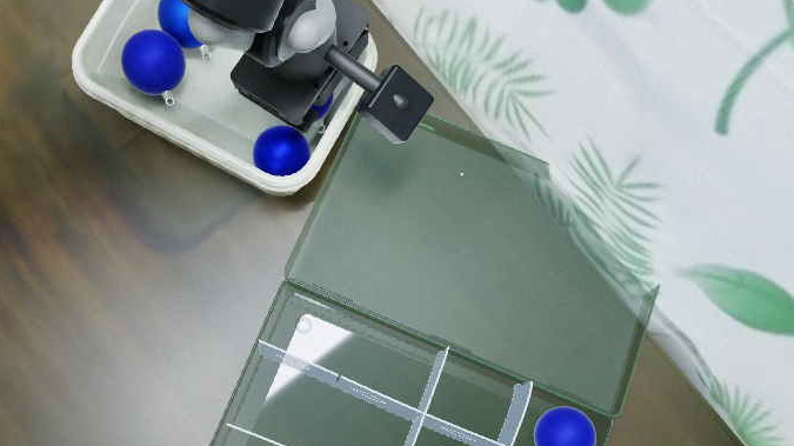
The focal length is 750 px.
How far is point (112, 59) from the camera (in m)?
0.657
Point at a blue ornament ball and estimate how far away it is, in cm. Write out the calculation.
Location: (158, 67)
Edges: (122, 54), (184, 74)
Size in the image = √((184 - 122)² + (74 - 54)²) = 65 px
Physical size ≈ 5.4 cm
Depth = focal length × physical size / size in the image = 750 × 5.4 / 65 = 62.3 cm
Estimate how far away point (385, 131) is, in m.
0.562
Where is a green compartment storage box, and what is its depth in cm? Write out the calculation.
Location: (322, 428)
Edges: (276, 294), (609, 436)
Size in the image = √((609 - 276)² + (436 - 294)²) = 362 px
Physical size ≈ 30.7 cm
Depth = focal length × physical size / size in the image = 750 × 30.7 / 362 = 63.6 cm
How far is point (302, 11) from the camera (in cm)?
45.9
